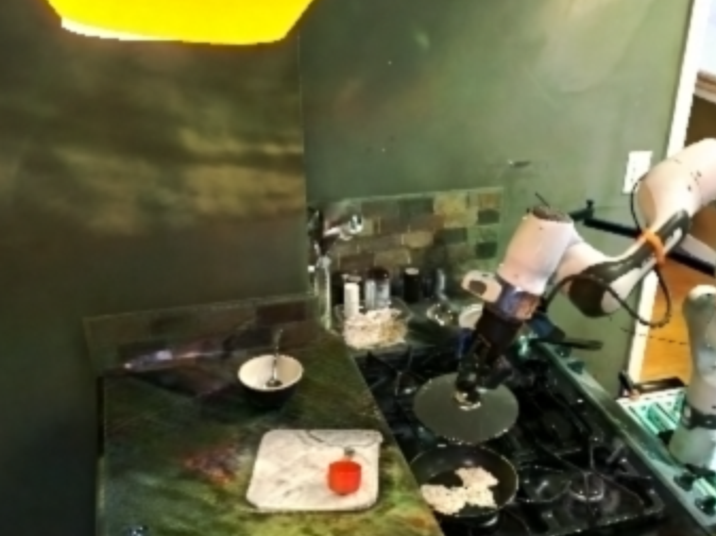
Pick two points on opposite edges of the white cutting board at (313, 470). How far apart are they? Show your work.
True size ~ 20.2 cm
Edge pixels: (252, 470), (378, 470)
Apparent size = 378 - 252 = 126 px
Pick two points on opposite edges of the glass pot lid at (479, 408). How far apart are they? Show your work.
True size ~ 19.1 cm
Edge pixels: (412, 408), (518, 408)
Apparent size = 518 - 412 = 106 px
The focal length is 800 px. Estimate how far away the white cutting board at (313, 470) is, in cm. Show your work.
Depth = focal length * true size / apparent size = 800 * 20.2 / 126 = 128.3 cm
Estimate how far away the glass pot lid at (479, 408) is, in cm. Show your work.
Depth = focal length * true size / apparent size = 800 * 19.1 / 106 = 144.2 cm
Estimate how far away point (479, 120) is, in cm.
212.2
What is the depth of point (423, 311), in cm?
220.2
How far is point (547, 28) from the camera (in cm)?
206.7
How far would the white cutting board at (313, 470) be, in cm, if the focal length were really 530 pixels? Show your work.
Depth = focal length * true size / apparent size = 530 * 20.2 / 126 = 85.0 cm
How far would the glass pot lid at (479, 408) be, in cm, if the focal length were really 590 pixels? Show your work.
Depth = focal length * true size / apparent size = 590 * 19.1 / 106 = 106.3 cm
